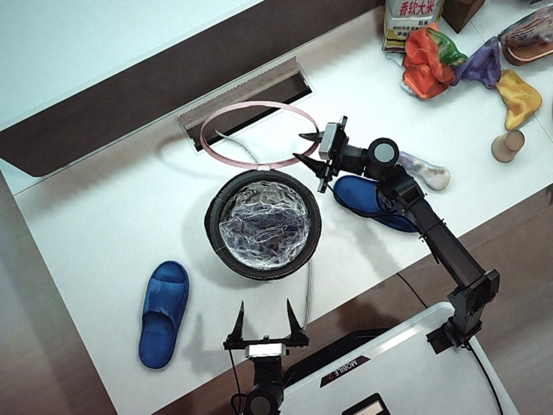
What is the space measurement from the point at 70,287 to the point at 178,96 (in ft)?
1.901

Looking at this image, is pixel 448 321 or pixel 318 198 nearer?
pixel 448 321

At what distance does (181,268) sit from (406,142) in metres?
0.703

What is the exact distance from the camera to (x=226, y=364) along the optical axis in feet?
4.963

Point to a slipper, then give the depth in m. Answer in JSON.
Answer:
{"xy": [173, 281], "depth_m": 1.539}

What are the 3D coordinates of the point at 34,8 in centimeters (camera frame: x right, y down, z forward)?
(-70.3, -58.0, 172.9)

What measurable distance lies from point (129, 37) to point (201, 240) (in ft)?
2.068

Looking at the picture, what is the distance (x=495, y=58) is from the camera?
1568 millimetres

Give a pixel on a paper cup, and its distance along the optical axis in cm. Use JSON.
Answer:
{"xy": [508, 145], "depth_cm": 153.2}

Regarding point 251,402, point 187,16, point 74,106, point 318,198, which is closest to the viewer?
point 251,402

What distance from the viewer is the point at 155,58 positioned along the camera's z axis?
1.340m

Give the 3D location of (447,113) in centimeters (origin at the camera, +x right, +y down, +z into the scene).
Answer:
(48.3, -26.6, 163.4)

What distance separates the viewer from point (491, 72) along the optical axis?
1593 mm

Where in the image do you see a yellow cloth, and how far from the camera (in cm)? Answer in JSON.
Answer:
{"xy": [516, 94], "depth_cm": 160.9}

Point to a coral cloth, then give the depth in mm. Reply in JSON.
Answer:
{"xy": [426, 67], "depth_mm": 1587}

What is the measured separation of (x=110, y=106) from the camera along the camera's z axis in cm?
143.7

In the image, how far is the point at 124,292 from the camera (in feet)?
5.107

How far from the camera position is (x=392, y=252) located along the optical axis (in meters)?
1.559

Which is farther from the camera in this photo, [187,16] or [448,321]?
[187,16]

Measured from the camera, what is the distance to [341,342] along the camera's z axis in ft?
6.994

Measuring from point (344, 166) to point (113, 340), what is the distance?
78.5cm
